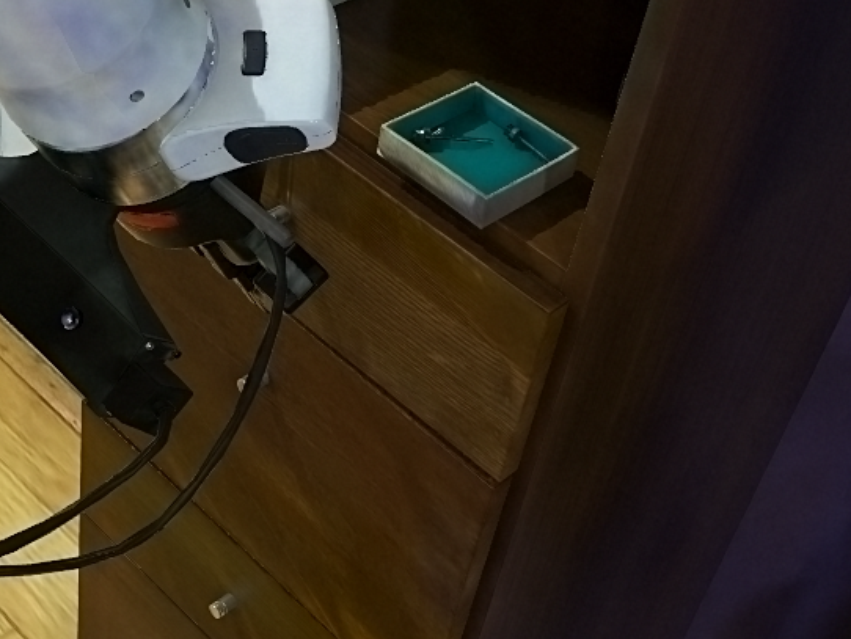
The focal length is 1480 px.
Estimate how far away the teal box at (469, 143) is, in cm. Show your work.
True size ≈ 7.6 cm
Edges: (420, 108), (540, 195)
Size in the image = √((540 − 420)² + (195 − 108)²) = 148 px
Depth = focal length × true size ÷ size in the image = 1480 × 7.6 ÷ 148 = 76.0 cm
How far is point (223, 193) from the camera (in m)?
0.609
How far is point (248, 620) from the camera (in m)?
1.036
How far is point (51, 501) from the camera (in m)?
1.931
